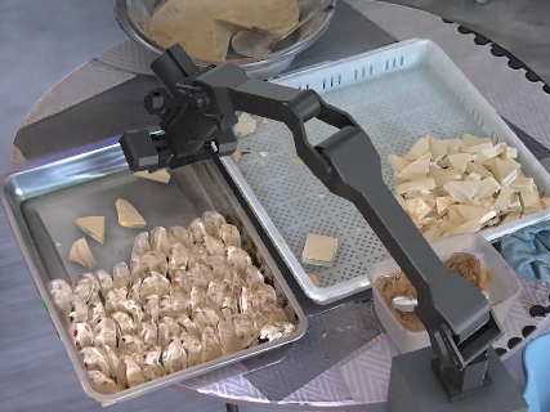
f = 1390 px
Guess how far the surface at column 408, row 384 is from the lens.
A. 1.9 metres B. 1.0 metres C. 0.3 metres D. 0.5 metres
A. 1.9 metres
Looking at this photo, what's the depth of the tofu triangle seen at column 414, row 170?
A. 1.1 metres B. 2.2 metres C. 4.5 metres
B. 2.2 metres
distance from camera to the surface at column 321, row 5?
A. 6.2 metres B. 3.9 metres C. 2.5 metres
C. 2.5 metres
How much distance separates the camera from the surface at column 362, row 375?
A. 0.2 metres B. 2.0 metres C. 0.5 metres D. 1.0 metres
B. 2.0 metres
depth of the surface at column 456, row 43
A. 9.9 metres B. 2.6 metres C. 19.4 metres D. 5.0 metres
B. 2.6 metres
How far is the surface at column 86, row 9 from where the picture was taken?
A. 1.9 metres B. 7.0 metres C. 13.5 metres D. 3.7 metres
D. 3.7 metres
